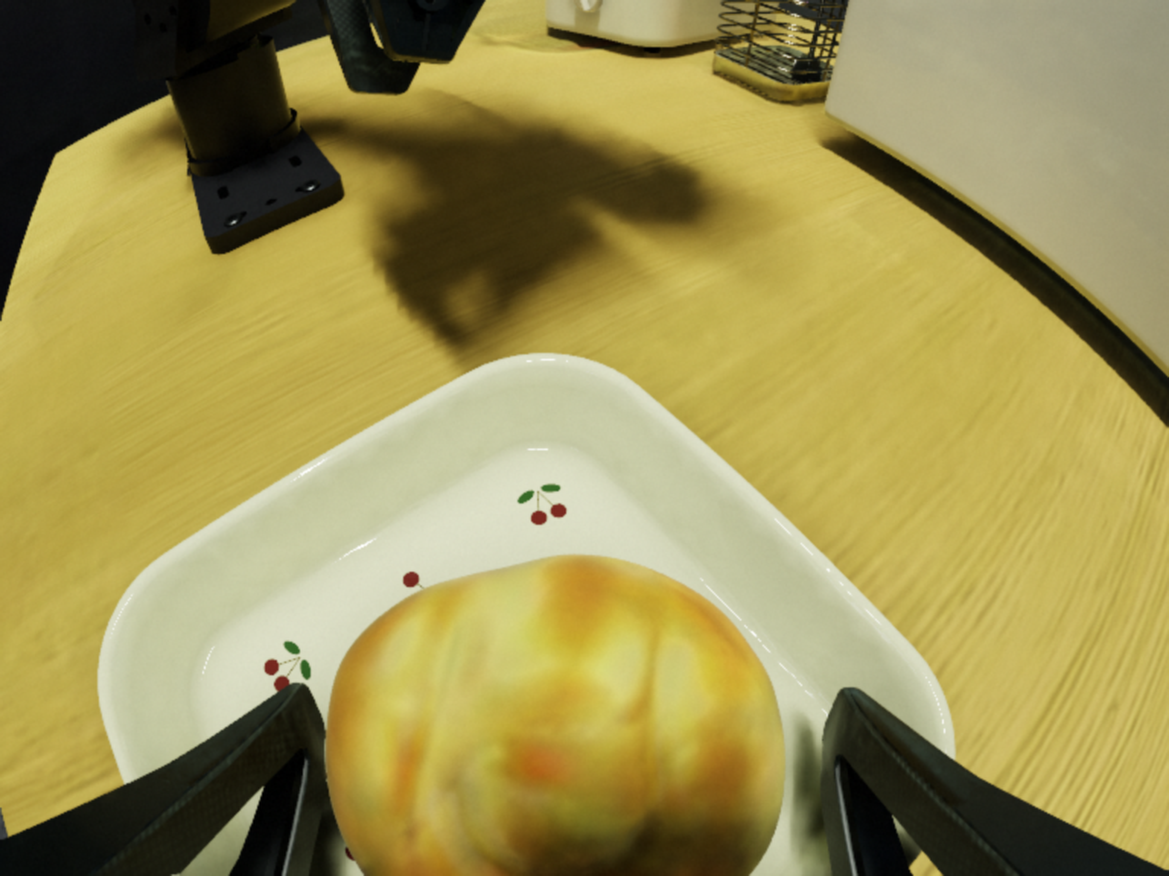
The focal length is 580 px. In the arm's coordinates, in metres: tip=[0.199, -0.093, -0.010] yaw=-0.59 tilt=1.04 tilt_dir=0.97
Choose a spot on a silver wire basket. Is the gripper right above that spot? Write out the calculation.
Silver wire basket: pixel (767, 82)
Where the gripper would land: (566, 745)
Error right in the image ~ 0.123 m
Error up in the image ~ 0.366 m
Image right, in the arm's axes = (cos(yaw), sin(yaw)) = (cos(-0.59), sin(-0.59)) = (0.831, -0.556)
Image up, in the arm's axes = (-sin(yaw), cos(yaw)) = (0.556, 0.831)
Move = error right * image right + error up * image up = 0.123 * (0.831, -0.556) + 0.366 * (0.556, 0.831) = (0.306, 0.236) m
New position = tip + move = (0.199, -0.093) + (0.306, 0.236) = (0.505, 0.143) m
Distance to move = sqrt(0.306**2 + 0.236**2) = 0.386 m
Lined up (within 0.02 m)? 0.386 >= 0.02, so no
